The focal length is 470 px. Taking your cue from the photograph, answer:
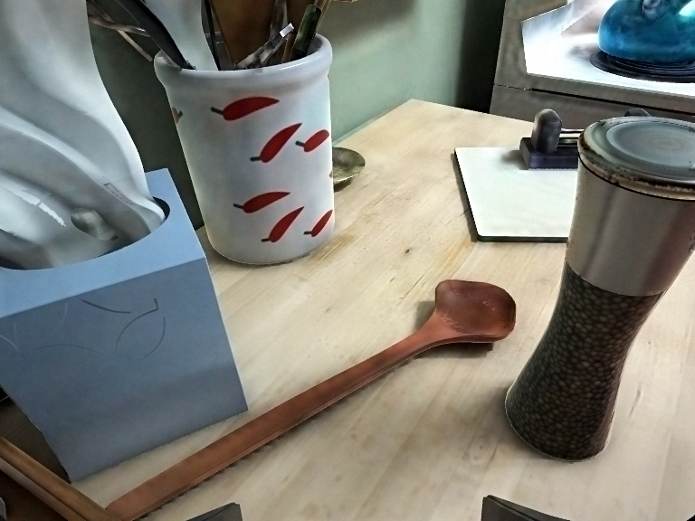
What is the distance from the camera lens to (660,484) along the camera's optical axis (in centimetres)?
27.1

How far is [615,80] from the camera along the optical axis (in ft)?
2.602

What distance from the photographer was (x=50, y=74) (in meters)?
0.220

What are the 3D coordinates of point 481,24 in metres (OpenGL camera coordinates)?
(0.269, 0.472, -0.945)

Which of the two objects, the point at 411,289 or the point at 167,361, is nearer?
the point at 167,361

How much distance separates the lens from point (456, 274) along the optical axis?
16.67 inches

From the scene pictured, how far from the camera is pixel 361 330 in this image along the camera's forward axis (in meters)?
0.374

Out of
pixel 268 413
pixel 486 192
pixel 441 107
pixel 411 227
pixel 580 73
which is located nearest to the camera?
pixel 268 413

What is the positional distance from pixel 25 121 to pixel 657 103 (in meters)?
0.865

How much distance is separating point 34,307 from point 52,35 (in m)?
0.123

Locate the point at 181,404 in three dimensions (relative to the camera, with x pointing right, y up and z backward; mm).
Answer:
(-101, -88, -287)

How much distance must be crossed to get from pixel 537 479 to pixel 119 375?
0.244 meters

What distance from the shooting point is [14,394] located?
0.757ft

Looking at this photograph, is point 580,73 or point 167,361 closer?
point 167,361

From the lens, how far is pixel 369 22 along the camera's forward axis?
63.8 cm

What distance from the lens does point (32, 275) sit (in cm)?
23.0

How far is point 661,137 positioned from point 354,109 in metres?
0.525

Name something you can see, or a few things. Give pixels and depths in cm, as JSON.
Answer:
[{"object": "blue tissue box", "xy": [90, 345], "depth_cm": 23.6}, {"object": "pepper grinder", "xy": [570, 350], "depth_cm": 24.8}, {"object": "wooden spoon", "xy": [454, 317], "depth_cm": 36.6}, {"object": "black kitchen gadget", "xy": [556, 150], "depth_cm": 55.1}]
